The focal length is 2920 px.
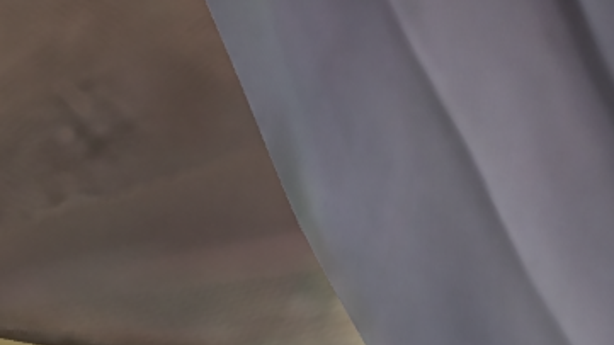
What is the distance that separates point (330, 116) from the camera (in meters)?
0.927

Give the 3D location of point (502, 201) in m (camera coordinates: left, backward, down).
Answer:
(-0.059, -0.874, 0.009)

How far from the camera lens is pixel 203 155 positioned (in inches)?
37.74

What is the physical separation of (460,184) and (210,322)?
95 millimetres

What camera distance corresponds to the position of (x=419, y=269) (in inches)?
35.25

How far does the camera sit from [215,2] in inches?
38.50

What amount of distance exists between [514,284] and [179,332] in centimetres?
11.7

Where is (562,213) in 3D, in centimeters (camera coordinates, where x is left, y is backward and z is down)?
(-7.5, -86.1, 1.2)

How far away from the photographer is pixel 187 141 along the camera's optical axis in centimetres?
96.2

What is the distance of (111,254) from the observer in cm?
93.7

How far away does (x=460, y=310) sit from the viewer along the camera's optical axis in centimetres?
88.0

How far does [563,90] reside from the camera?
0.877m

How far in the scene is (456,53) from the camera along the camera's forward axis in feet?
2.951

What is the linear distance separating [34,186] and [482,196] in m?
0.161

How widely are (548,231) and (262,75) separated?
0.137m

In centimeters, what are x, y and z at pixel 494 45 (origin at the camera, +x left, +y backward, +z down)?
(-5.7, -89.4, -3.9)
